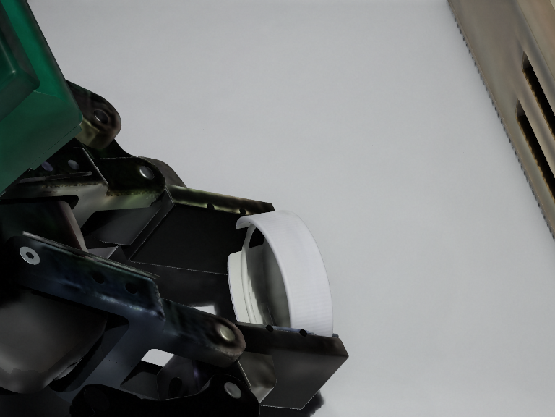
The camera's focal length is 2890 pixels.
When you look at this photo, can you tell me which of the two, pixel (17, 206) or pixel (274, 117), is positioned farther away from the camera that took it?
pixel (274, 117)
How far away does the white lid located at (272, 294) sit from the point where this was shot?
28.9 inches
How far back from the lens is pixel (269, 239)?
27.6 inches
